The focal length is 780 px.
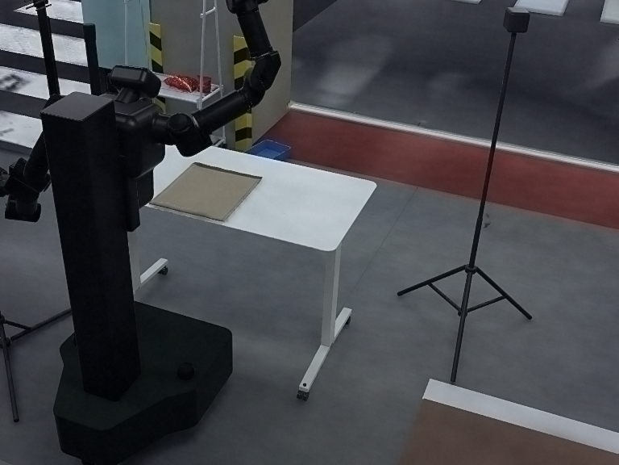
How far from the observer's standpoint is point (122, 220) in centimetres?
260.7

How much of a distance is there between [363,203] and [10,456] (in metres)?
1.72

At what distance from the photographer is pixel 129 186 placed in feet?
8.40

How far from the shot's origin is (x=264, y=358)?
3585 millimetres

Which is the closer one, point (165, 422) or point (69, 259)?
point (69, 259)

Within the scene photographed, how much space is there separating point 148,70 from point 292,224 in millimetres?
855

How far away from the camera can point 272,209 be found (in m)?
3.17

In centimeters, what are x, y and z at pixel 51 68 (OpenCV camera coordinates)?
(-154.5, -98.4, 468.1)

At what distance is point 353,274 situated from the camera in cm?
418.0

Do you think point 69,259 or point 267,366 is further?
point 267,366

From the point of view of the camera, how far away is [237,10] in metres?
2.47

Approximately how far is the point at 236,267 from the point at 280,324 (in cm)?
53.9

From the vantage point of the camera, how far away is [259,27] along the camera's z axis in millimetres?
2504

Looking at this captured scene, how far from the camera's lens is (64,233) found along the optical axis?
2521mm

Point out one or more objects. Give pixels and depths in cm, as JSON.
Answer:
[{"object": "flat brown rectangle", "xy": [206, 200], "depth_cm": 319.4}, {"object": "rack", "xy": [200, 94], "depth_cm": 485.6}]

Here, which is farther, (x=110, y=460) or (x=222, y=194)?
(x=222, y=194)

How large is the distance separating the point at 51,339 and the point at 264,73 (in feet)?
6.03

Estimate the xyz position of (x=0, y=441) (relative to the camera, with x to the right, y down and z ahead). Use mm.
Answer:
(-1228, 828, 3100)
